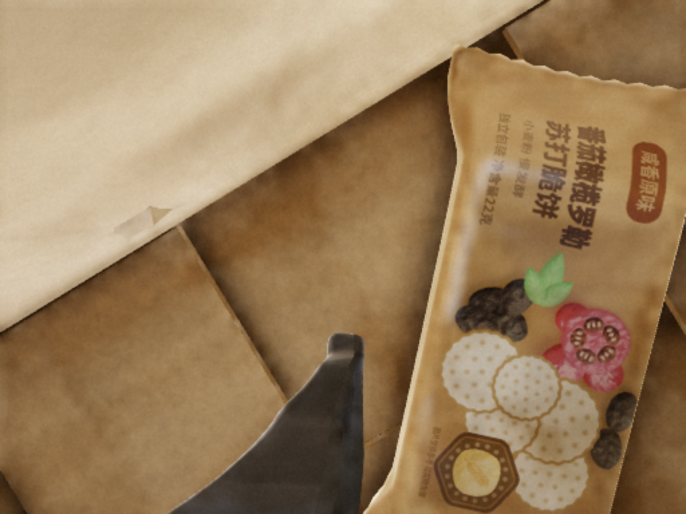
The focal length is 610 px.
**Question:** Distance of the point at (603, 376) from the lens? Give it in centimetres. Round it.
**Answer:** 14 centimetres

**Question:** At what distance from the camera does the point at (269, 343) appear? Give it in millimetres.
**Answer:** 170 millimetres

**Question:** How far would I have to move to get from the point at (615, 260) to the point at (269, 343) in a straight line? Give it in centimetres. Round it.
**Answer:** 9 centimetres

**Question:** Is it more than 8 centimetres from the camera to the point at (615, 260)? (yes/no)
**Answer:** yes

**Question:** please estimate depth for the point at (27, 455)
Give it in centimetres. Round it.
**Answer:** 17 centimetres

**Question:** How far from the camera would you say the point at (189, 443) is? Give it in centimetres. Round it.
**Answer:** 17 centimetres

